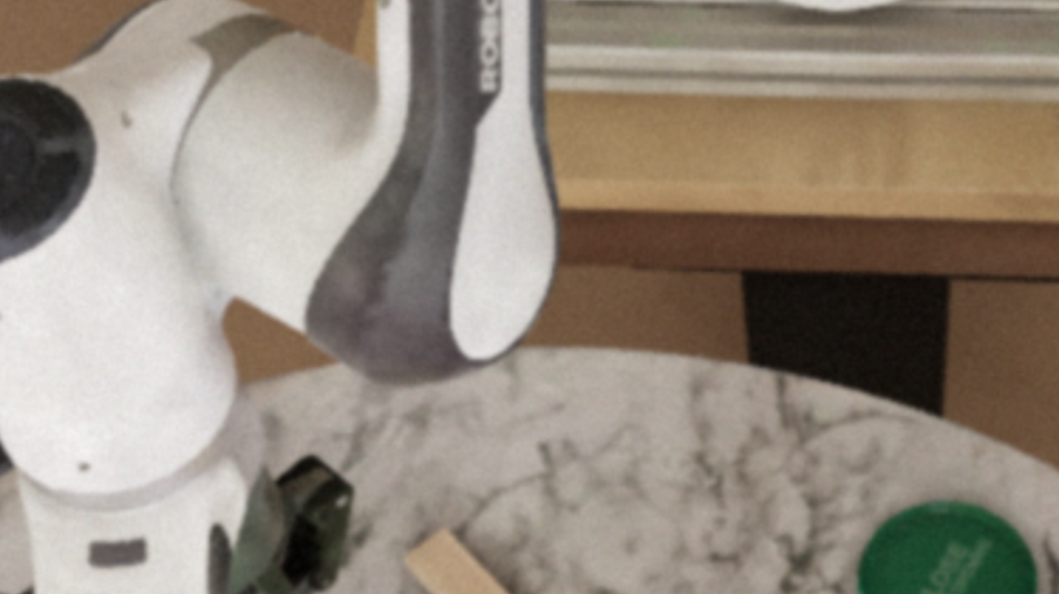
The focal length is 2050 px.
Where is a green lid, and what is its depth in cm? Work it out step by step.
Pixel: (941, 569)
Edge pixels: (857, 582), (1036, 582)
Span in the image = 1036 - 857 = 179 px
True span ~ 8.6 cm
Depth = focal length * true span / span in the image = 2050 * 8.6 / 179 = 98.5 cm
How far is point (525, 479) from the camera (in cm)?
104.0
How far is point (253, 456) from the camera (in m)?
0.776
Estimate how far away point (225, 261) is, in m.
0.703
